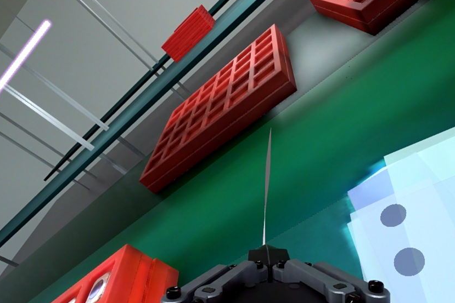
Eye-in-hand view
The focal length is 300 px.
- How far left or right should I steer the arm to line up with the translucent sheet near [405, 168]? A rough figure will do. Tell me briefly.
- 15cm right.
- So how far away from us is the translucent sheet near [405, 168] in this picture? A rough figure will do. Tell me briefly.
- The translucent sheet near [405, 168] sits about 31cm away.
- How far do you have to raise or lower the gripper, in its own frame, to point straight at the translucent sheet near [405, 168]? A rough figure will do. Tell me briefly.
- 6cm up in the tool frame.
